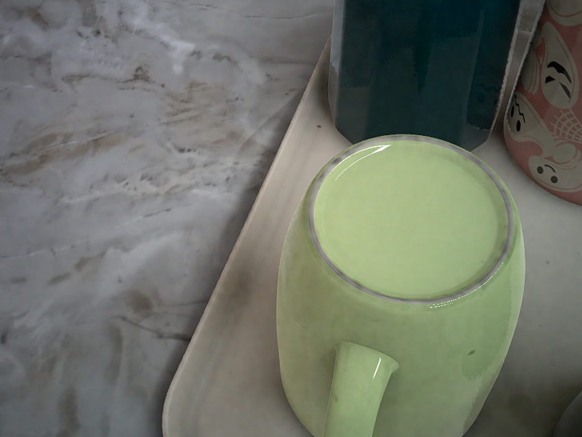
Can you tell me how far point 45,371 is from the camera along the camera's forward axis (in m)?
0.281

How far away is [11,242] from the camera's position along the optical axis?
31.8 centimetres

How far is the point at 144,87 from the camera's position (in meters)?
0.370

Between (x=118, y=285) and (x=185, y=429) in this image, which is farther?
(x=118, y=285)

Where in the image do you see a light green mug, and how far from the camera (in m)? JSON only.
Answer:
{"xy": [412, 268], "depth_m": 0.181}

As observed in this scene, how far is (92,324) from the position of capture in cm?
29.2

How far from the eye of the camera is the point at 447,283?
178mm

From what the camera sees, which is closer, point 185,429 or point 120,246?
point 185,429

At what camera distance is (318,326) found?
0.191 metres

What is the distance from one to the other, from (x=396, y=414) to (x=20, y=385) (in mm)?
159

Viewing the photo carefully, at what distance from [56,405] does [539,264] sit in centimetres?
20.8

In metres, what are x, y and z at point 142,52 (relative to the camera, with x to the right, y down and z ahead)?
(-0.083, -0.093, 0.386)

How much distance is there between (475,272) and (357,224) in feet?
0.111

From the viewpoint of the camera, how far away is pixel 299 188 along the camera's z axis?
0.323 metres

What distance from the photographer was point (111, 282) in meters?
0.304

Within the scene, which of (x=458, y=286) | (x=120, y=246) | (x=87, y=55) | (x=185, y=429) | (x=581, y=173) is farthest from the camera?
(x=87, y=55)

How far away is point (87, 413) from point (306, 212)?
0.141 metres

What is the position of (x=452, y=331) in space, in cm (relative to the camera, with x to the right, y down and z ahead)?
(4.2, 2.9, 17.8)
